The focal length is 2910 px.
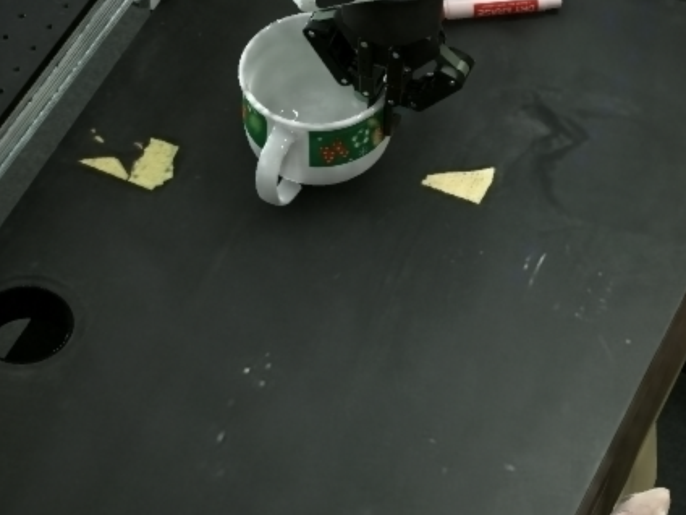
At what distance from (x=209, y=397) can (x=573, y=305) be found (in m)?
0.283

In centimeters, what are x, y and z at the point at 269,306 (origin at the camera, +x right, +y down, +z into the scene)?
(-5.5, 3.7, 216.5)

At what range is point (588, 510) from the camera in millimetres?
2107

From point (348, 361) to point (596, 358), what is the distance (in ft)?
0.598

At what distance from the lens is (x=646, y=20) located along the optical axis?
2358mm

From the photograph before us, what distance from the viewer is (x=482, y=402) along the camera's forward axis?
2111mm

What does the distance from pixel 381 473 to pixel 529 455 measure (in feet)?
0.354

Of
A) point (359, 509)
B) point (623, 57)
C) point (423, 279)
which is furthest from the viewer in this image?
point (623, 57)

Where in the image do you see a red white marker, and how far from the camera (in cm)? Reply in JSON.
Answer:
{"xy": [476, 4], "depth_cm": 234.3}

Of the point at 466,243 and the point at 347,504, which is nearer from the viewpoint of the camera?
the point at 347,504

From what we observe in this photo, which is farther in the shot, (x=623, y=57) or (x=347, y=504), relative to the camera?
(x=623, y=57)

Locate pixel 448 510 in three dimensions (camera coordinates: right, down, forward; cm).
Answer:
(7.5, 17.9, 205.0)

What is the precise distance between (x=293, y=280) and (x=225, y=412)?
5.18 inches

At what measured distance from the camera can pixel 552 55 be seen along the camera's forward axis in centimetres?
233.1

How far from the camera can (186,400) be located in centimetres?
210.9

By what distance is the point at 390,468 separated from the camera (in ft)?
6.799

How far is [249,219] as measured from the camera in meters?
2.219

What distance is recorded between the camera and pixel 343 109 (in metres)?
2.270
